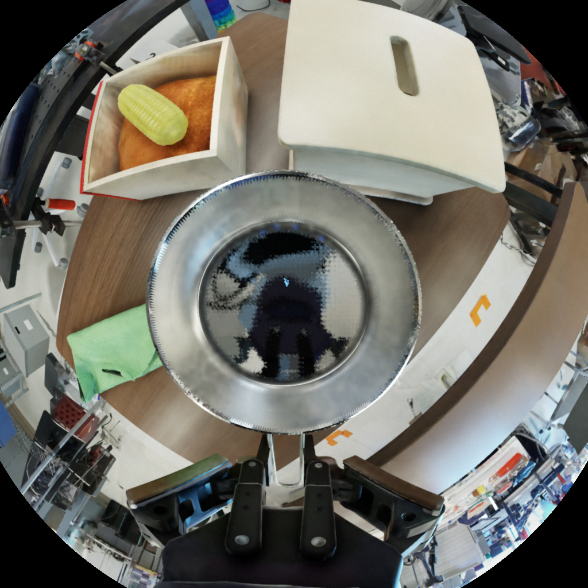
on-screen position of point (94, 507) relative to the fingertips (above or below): below
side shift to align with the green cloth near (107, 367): 25.8 centimetres to the left
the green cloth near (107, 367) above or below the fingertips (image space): above
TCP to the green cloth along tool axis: 10.0 centimetres
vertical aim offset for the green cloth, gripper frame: 1.5 centimetres up
